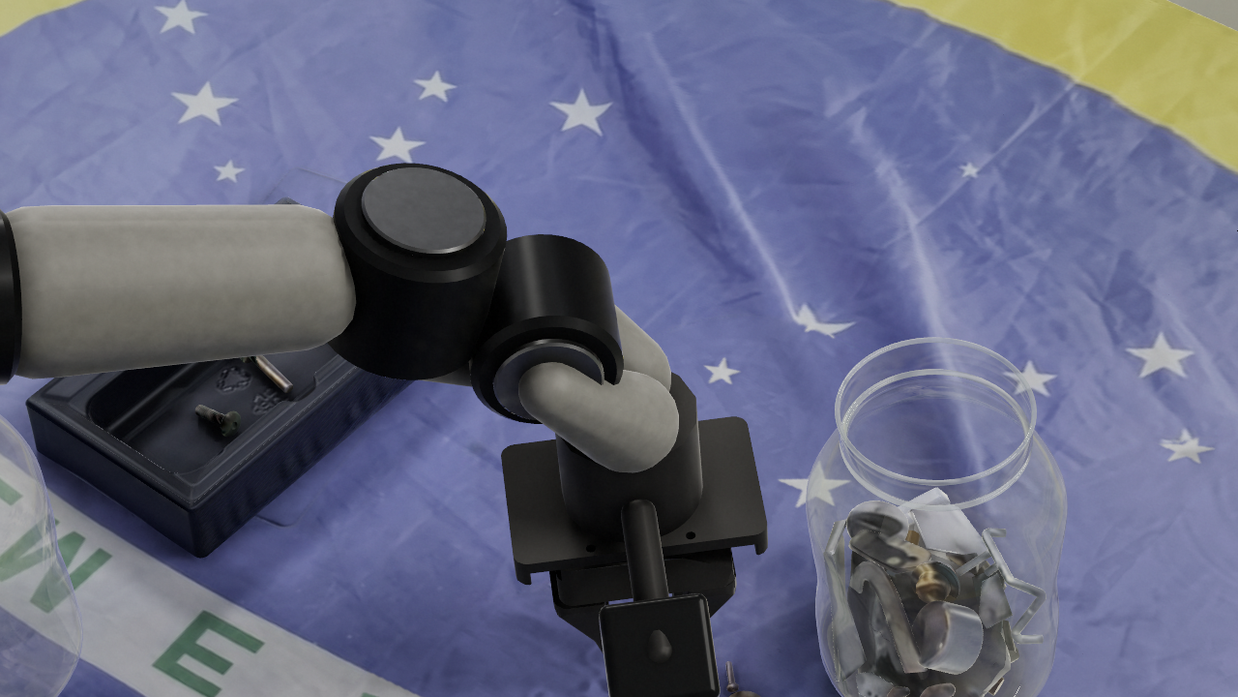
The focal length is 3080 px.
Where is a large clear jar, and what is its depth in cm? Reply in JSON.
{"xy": [934, 461], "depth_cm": 130.4}
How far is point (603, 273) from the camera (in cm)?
117.5
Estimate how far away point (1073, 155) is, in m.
1.541
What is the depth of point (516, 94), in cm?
159.9
